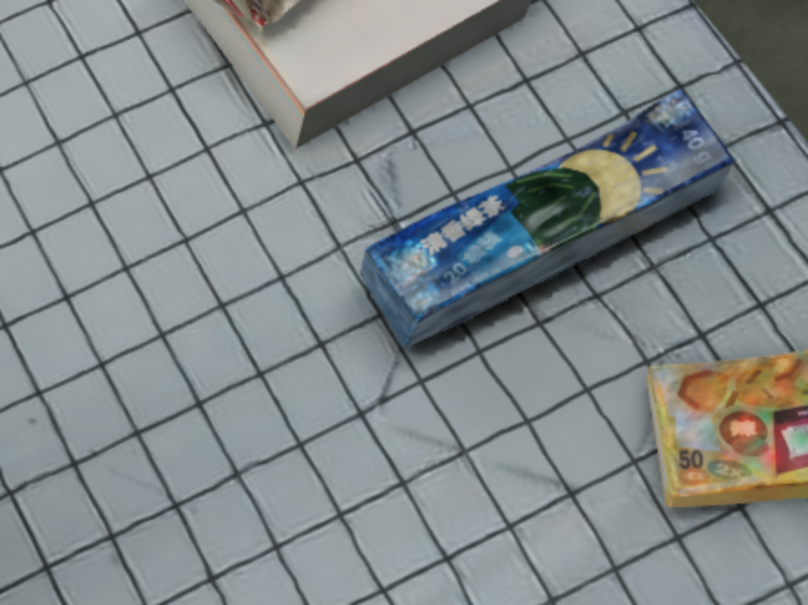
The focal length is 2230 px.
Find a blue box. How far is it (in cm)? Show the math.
Pixel: (511, 250)
Edge pixels: (376, 303), (715, 132)
Apparent span = √((715 − 376)² + (303 − 132)²) = 380 px
Physical span ≈ 21.3 cm
Depth = focal length × physical span ÷ apparent span = 2230 × 21.3 ÷ 380 = 125.0 cm
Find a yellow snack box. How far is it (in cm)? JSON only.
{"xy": [792, 442], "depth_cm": 117.9}
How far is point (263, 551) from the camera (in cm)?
119.2
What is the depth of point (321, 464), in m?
1.22
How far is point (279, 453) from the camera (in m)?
1.22
